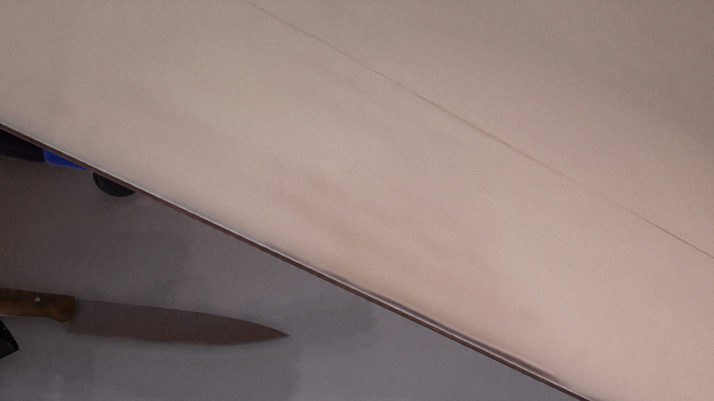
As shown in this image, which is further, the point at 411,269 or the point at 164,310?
the point at 164,310

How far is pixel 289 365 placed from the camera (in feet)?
3.91

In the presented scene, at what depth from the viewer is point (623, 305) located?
3.422ft

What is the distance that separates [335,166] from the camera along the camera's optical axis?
937 millimetres

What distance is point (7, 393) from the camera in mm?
1140

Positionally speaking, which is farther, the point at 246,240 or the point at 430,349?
the point at 430,349

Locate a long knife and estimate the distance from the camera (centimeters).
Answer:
(77, 310), 119.3 centimeters

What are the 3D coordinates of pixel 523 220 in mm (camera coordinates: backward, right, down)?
(-1028, 125, 15)

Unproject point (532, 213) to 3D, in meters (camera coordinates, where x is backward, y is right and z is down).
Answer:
(-1.039, 0.132, 0.010)

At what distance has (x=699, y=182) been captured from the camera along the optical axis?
1.21 meters

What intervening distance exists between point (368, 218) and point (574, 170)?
0.24 metres

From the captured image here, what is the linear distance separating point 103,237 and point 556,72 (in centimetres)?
43.6

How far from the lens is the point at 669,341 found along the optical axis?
1053 millimetres

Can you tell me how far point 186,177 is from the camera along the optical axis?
851 mm

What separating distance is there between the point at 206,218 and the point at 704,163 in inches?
22.02

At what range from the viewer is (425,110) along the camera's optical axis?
103.0 cm

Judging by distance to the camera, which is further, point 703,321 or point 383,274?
point 703,321

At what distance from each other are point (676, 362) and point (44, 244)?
0.57 metres
